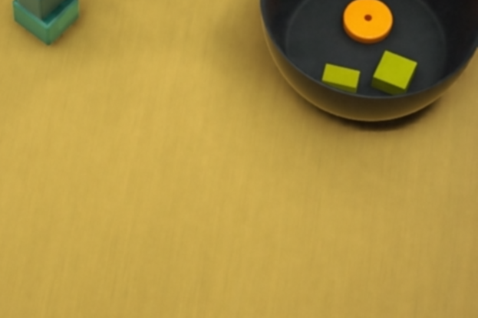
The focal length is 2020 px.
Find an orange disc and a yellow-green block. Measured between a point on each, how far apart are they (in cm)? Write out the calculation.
Orange disc: pixel (354, 11), depth ≈ 157.4 cm
Yellow-green block: pixel (398, 77), depth ≈ 153.6 cm
Difference across the image ≈ 5.9 cm
Depth difference = 157.4 - 153.6 = 3.8 cm
Straight-line distance = √(difference across the image² + depth difference²) = √(5.9² + 3.8²) = 7.0 cm
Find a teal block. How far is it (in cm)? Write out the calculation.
Position in the image: (57, 24)
Edge pixels: (17, 23), (78, 16)
Apparent size = √((78 - 17)² + (23 - 16)²) = 61 px
Physical size ≈ 4.8 cm
Distance from the camera = focal length · physical size / apparent size = 2020 · 4.8 / 61 = 159.0 cm
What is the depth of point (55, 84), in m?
1.548
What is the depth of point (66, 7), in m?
1.552
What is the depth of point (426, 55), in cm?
156.4
